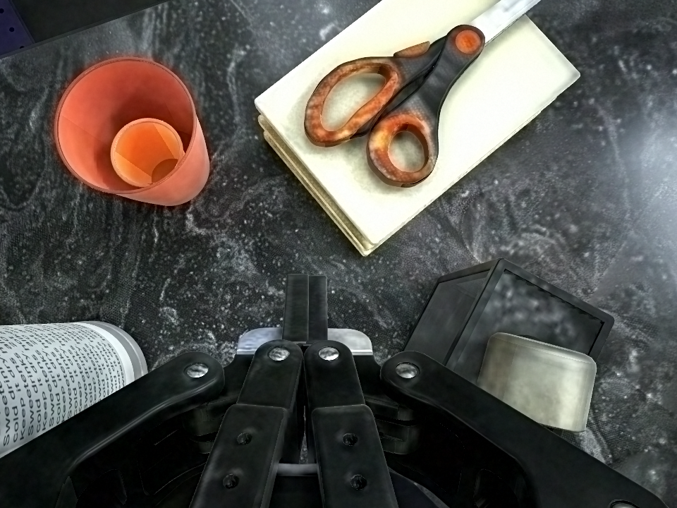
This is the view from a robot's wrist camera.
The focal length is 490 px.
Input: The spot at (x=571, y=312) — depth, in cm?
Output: 22.2 cm
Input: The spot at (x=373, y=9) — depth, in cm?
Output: 29.1 cm
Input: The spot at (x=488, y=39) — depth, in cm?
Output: 28.2 cm
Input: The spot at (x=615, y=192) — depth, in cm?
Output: 34.5 cm
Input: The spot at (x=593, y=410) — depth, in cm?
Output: 32.7 cm
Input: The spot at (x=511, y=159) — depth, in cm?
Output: 34.5 cm
